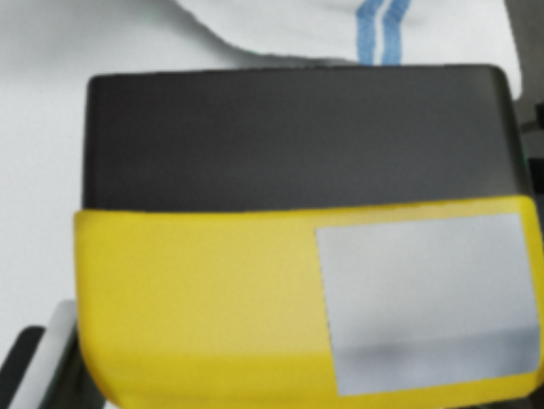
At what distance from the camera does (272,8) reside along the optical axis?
0.23 metres

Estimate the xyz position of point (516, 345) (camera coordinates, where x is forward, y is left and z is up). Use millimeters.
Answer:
(72, -36, -23)

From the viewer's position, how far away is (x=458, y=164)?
3.08 inches

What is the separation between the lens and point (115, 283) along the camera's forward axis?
7.9cm

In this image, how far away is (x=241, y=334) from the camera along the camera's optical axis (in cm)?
7.6

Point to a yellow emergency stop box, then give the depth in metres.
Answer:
[241, 193], 0.082 metres

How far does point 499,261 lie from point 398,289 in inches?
0.64

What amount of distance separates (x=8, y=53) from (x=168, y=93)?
7.84 inches

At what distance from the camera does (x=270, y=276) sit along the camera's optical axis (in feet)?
0.25

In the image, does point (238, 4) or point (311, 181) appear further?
point (238, 4)

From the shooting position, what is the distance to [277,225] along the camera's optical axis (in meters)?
0.08

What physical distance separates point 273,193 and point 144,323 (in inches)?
1.13

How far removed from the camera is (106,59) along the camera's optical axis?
0.24 m

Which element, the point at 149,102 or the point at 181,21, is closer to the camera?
the point at 149,102

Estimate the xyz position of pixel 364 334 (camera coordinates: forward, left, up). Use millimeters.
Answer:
(74, -13, -19)

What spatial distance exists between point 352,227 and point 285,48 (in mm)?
176

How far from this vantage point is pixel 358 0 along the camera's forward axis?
230 millimetres
